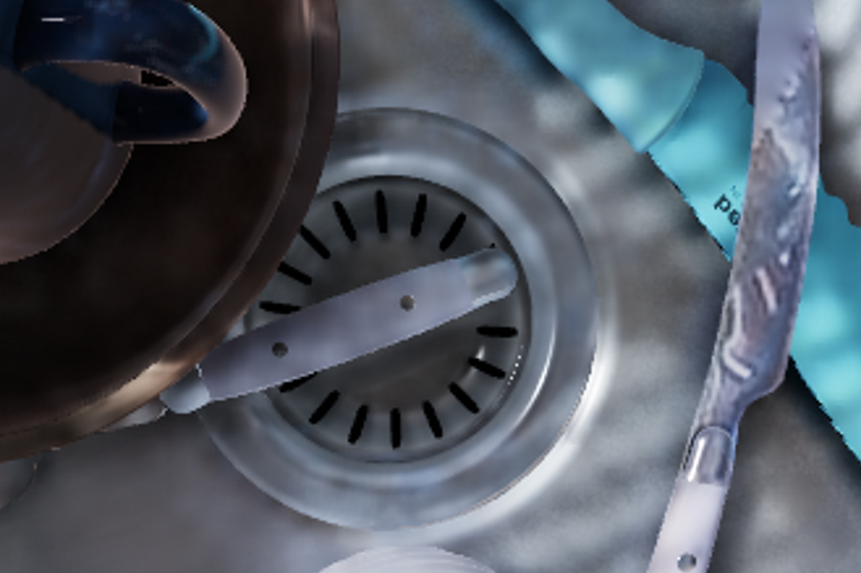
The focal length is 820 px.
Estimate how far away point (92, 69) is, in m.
0.169
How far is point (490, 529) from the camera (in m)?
0.209
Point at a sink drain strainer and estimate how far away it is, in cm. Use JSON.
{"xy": [514, 197], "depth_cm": 21.2}
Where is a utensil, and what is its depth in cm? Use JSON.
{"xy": [312, 336], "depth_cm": 21.0}
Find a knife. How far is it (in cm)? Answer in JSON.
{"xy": [791, 98], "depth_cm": 18.7}
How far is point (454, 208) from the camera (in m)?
0.227
